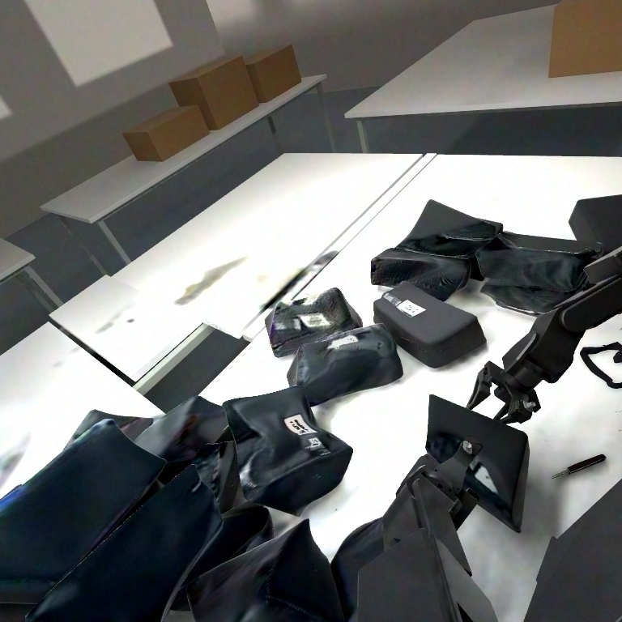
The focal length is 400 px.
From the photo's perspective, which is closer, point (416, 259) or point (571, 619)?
point (571, 619)

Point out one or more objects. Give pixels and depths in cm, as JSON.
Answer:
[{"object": "black pouch", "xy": [341, 357], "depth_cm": 96.9}]

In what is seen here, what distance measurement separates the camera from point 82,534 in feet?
2.338

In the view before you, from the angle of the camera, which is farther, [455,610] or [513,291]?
[513,291]

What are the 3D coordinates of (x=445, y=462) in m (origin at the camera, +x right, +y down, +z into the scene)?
(0.211, 0.237, 0.624)

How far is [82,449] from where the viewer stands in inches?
31.28

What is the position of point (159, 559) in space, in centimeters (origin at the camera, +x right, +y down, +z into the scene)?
(-26.0, 42.4, 68.3)

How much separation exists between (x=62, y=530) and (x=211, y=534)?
0.265 metres

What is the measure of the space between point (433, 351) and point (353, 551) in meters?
0.468

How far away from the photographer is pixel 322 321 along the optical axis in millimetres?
1122

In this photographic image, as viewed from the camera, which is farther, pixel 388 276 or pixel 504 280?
pixel 388 276

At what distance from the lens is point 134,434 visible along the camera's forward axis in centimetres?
107.1

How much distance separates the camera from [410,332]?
0.988 m

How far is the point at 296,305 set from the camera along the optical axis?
3.922ft

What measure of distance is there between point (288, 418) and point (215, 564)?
0.993 ft

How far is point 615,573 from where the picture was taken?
0.239 m

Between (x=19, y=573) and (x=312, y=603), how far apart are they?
1.606 ft

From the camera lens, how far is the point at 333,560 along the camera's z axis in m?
0.701
